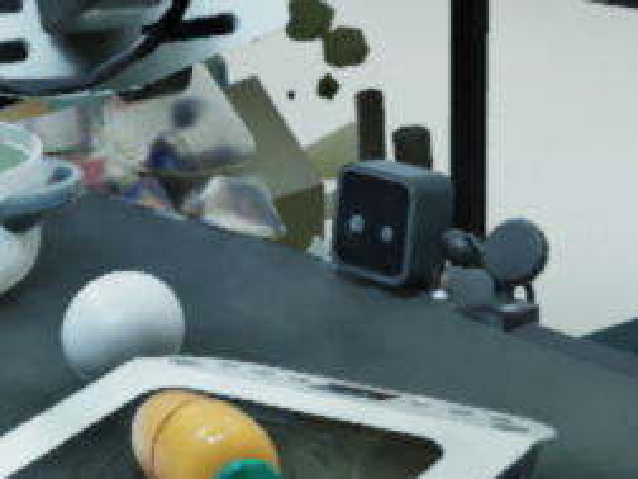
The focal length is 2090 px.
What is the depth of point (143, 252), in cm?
94.7
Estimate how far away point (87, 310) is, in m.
0.776
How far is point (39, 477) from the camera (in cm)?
65.1
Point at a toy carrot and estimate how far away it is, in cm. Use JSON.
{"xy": [216, 437], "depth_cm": 59.0}
